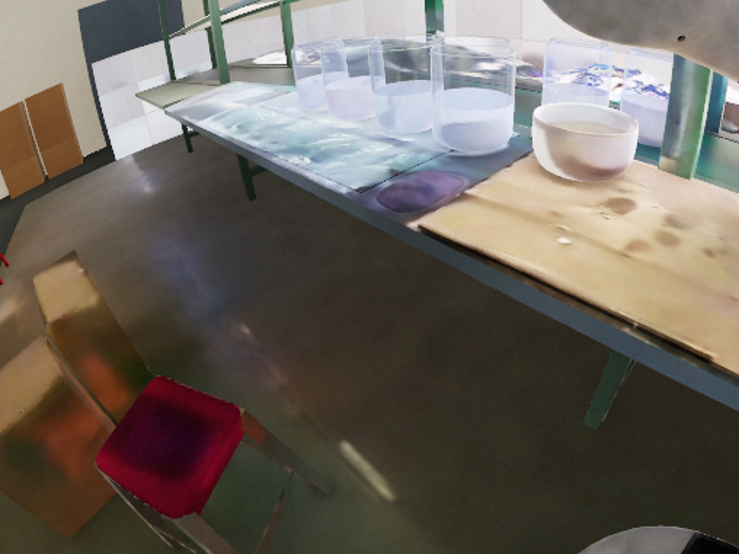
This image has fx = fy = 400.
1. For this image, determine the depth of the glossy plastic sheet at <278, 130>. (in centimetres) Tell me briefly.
The depth is 96.8cm.
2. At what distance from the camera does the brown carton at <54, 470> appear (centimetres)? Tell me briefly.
Estimated at 77.3cm.
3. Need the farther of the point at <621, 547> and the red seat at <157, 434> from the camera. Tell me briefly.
The red seat at <157, 434> is more distant.
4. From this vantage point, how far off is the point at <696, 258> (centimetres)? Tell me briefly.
Estimated at 34.6cm.
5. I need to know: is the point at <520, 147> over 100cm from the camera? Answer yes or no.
no
